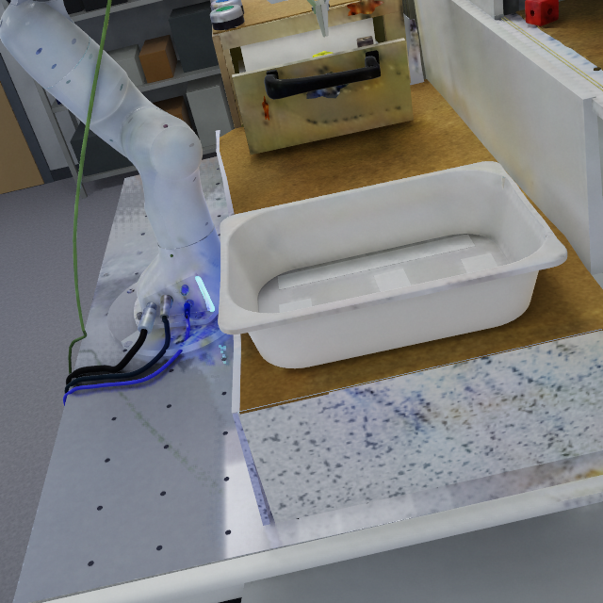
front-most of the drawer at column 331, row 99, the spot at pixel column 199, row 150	The spot at pixel column 199, row 150.
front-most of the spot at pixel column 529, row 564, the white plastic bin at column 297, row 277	The spot at pixel column 529, row 564.
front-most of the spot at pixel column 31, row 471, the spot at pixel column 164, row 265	The spot at pixel column 164, row 265.
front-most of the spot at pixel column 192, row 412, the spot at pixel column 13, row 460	The spot at pixel column 192, row 412.
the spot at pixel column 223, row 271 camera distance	3.1 ft.
